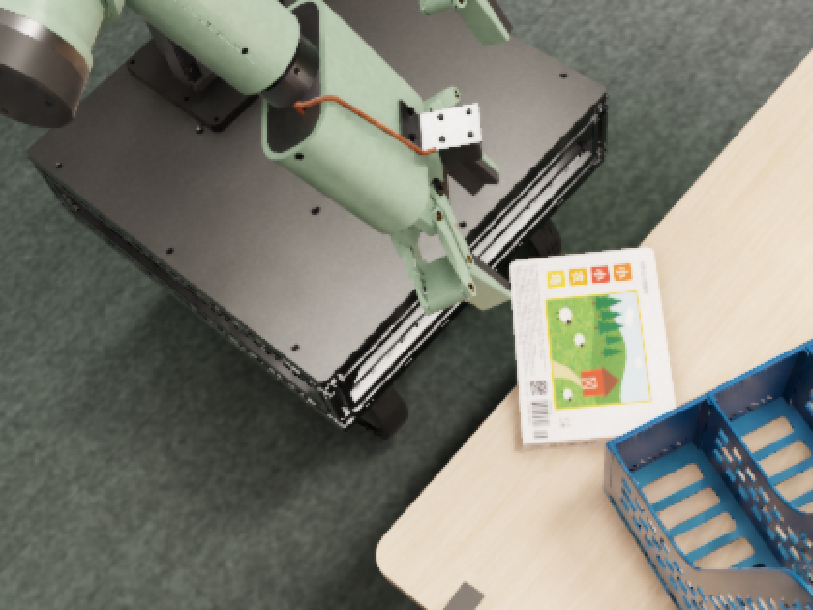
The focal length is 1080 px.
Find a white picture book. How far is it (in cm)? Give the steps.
Pixel: (570, 392)
Edge pixels: (517, 356), (665, 341)
Size in pixels = sqrt((665 - 517)^2 + (356 - 341)^2) = 149 px
Real size ≈ 12.3 cm
Distance = focal length * real size / size in pixels = 1080 * 12.3 / 149 = 89.2 cm
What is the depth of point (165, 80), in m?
1.461
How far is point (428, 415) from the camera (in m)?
1.639
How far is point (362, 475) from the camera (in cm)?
161.5
